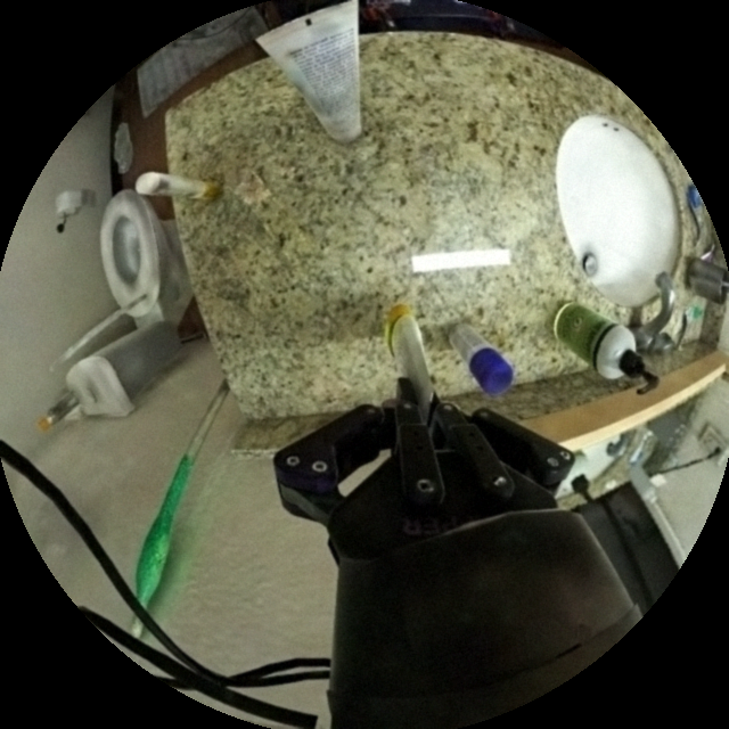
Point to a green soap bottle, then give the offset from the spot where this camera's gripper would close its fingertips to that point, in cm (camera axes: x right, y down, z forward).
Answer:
[601,335], offset (24.1, -5.1, 3.6)

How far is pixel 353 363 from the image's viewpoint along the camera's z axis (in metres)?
0.352

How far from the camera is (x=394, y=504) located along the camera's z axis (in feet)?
0.233

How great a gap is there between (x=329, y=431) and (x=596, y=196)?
0.665 meters

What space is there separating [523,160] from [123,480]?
0.813 m

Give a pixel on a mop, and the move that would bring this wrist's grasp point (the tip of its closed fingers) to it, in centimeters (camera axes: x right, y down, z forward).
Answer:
(156, 562), offset (-25.6, 19.5, -1.7)

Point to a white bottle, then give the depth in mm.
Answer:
[161,188], 151 mm

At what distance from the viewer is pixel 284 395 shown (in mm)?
382

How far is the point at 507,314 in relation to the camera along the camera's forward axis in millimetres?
309

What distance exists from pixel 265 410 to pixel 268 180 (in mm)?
338

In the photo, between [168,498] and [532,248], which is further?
[532,248]

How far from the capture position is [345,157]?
9.08 inches

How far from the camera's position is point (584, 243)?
0.370m

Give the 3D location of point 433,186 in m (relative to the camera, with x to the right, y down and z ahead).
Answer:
(0.079, -0.205, 0.242)

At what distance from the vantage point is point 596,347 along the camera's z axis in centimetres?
21.5

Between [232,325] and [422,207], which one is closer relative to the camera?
[422,207]

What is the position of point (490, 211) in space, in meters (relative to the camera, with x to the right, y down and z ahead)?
(0.152, -0.185, 0.249)

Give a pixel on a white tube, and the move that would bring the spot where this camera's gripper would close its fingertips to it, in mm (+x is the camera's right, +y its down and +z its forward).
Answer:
(411, 350), offset (0, -27, -1)

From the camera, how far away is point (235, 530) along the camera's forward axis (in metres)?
0.231

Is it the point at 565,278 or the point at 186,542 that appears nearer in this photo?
the point at 186,542

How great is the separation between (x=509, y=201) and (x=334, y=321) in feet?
0.906
